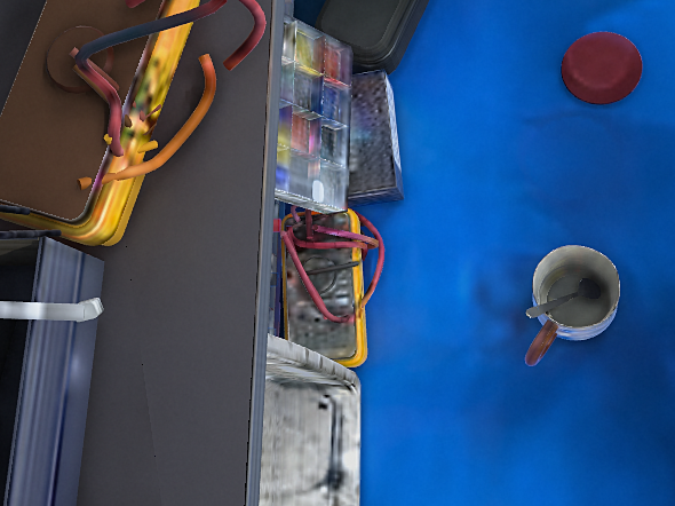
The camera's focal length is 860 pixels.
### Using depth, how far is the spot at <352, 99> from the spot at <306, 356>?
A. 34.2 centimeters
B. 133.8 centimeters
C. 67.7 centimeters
A

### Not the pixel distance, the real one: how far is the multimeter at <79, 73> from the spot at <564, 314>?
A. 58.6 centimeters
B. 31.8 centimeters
A

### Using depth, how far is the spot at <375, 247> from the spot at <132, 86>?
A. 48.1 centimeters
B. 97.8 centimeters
A

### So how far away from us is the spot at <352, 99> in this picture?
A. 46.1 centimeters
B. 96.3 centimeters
B

